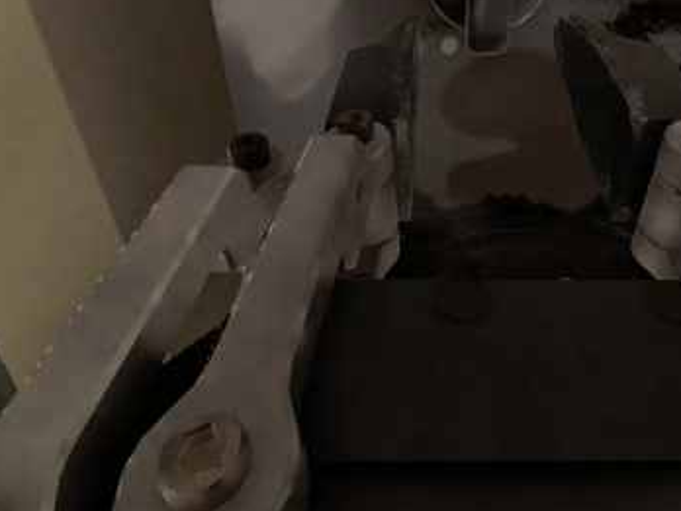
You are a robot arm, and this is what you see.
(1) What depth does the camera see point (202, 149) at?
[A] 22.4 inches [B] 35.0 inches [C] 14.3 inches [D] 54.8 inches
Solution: [C]
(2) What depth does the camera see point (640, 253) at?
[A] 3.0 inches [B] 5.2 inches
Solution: [A]
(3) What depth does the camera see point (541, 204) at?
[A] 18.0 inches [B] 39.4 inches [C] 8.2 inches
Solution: [C]
